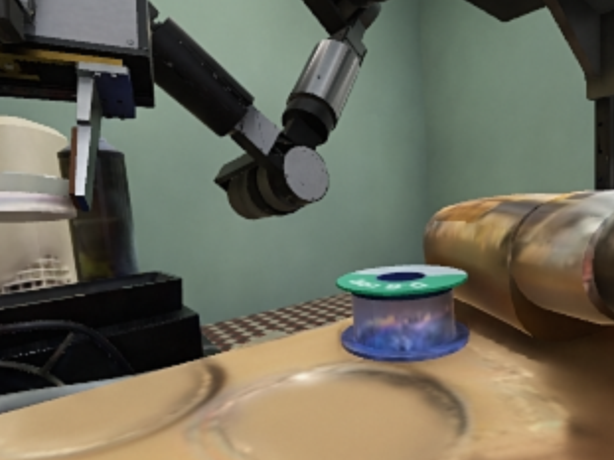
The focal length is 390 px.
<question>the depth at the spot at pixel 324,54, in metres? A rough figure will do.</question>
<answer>0.64</answer>
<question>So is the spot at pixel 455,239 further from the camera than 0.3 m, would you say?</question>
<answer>nope</answer>
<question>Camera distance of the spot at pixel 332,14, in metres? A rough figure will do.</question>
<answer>0.69</answer>
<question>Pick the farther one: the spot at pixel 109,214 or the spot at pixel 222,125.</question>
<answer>spot at pixel 109,214</answer>
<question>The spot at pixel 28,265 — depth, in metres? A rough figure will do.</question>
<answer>1.32</answer>
